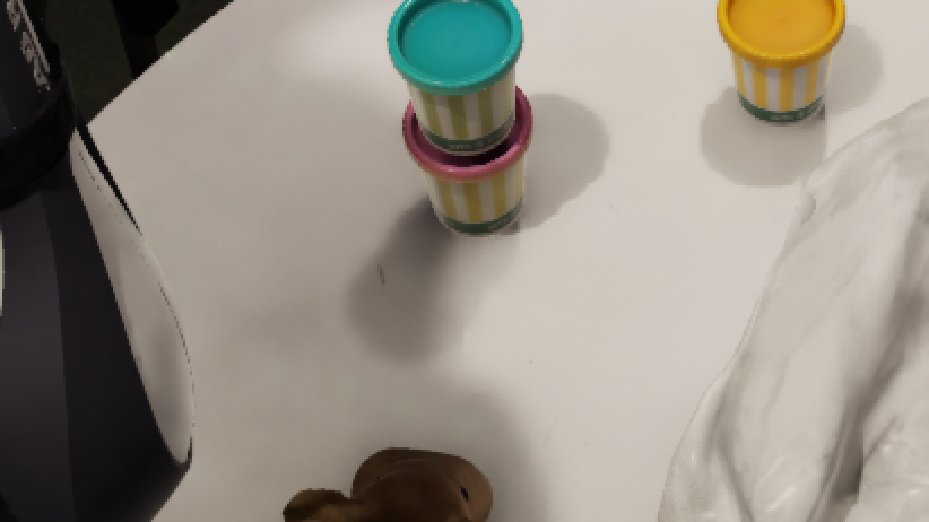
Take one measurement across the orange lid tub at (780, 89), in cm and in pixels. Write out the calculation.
True span ≈ 3.7 cm
Edges: (735, 87), (826, 87)
Span in pixels = 826 - 735 = 91 px
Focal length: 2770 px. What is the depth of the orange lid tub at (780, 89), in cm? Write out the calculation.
Depth = focal length * true span / span in pixels = 2770 * 3.7 / 91 = 112.6 cm
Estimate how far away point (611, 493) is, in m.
1.036
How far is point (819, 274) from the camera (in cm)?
100.3
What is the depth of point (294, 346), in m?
1.088
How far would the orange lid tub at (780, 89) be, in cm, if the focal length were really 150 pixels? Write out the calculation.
Depth = focal length * true span / span in pixels = 150 * 3.7 / 91 = 6.1 cm
